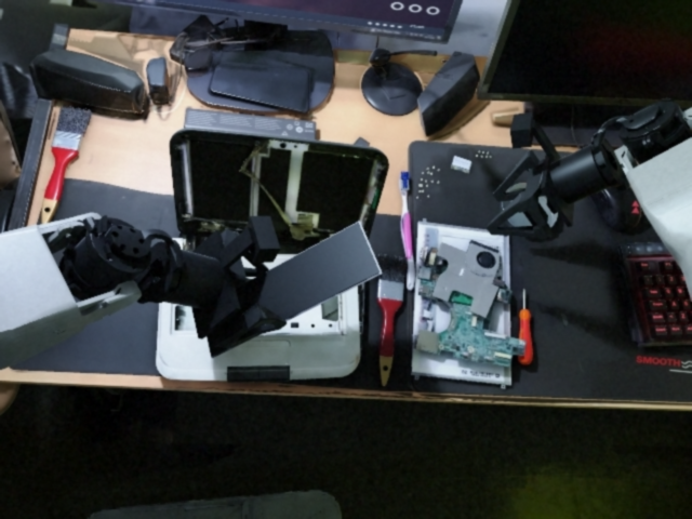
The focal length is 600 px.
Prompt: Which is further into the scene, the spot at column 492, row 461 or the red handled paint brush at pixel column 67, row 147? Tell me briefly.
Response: Probably the spot at column 492, row 461.

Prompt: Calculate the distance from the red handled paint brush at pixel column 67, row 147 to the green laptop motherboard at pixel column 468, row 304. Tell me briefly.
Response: My estimate is 62.5 cm.

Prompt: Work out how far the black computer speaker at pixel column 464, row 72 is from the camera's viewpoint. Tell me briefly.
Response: Somewhere near 96.0 cm.

